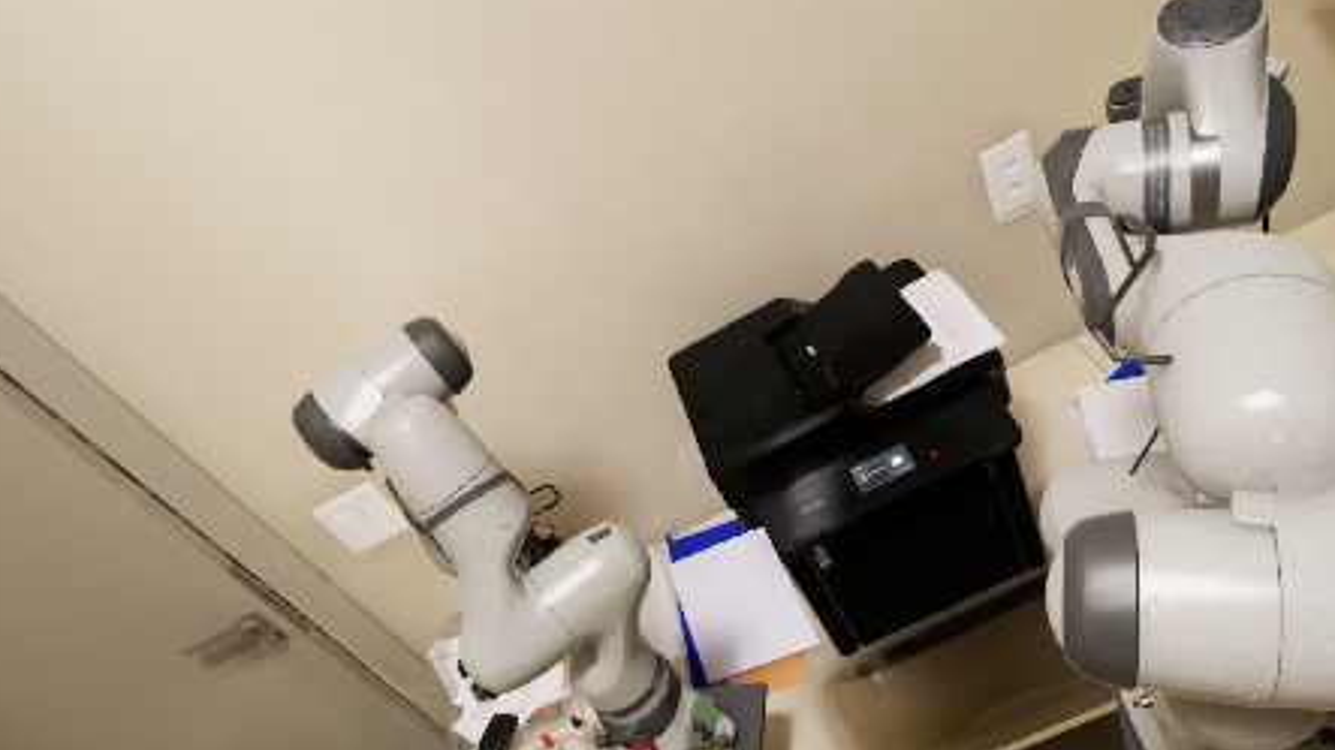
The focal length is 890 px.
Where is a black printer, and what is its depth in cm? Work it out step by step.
Location: (962, 522)
Edge pixels: (802, 301), (943, 608)
Apparent size = √((943 − 802)² + (608 − 301)²) = 338 px
Actual size ≈ 53.5 cm
Distance = focal length × actual size ÷ apparent size = 890 × 53.5 ÷ 338 = 140.9 cm
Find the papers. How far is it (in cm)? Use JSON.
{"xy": [519, 700], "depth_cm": 167.5}
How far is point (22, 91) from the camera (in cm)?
115.6
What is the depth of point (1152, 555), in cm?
48.0
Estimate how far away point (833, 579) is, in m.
1.347
